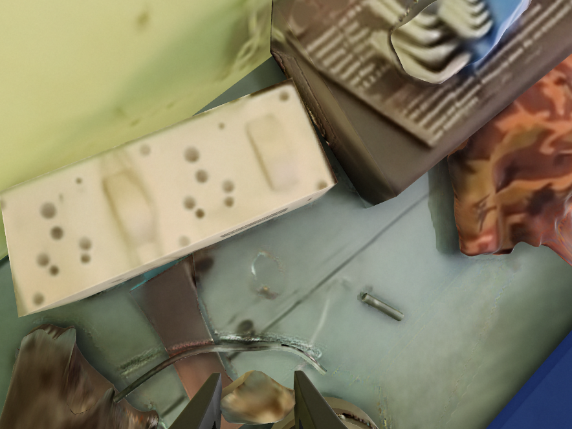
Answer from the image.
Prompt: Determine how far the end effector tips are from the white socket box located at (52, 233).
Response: 0.150 m

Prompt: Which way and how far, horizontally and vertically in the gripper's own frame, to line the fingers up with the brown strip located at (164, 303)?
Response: 0.073 m to the left; 0.031 m down

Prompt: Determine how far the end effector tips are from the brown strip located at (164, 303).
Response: 0.136 m

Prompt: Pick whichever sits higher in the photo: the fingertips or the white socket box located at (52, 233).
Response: the white socket box located at (52, 233)

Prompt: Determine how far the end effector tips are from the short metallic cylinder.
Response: 0.141 m

